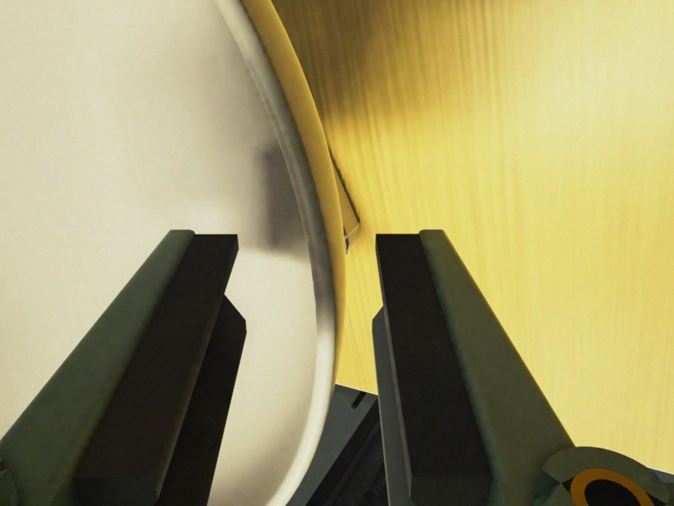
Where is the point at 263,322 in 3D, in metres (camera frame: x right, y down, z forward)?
(-0.018, 0.017, 0.129)

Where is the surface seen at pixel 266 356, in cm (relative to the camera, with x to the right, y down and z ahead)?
(-1.7, 2.5, 13.2)

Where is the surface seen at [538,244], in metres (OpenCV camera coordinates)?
(0.123, -0.005, 0.328)

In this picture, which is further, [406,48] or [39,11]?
[406,48]

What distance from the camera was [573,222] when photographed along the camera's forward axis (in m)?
0.310

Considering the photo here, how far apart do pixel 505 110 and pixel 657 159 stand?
0.080 m

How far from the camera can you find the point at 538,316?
0.354 metres

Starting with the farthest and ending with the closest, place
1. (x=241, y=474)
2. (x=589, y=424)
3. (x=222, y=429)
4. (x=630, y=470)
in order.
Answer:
1. (x=589, y=424)
2. (x=241, y=474)
3. (x=222, y=429)
4. (x=630, y=470)

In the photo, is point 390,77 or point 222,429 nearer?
point 222,429

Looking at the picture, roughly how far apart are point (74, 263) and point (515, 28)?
0.240 meters

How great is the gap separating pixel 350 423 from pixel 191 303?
6.039ft

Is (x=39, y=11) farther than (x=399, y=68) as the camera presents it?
No

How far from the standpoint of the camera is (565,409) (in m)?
0.380

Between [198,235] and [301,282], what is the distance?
1.22 inches

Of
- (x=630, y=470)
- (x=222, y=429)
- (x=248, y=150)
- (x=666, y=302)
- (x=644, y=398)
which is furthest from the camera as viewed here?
(x=644, y=398)

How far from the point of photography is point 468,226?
34.7cm

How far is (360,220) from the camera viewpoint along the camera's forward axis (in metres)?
0.391

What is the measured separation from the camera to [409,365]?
6.4cm

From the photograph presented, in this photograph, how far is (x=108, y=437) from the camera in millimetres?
54

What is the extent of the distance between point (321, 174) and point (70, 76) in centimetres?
6.8

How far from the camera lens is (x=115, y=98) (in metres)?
0.114

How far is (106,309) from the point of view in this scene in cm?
7.2

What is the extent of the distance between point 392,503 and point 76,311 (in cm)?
11.2
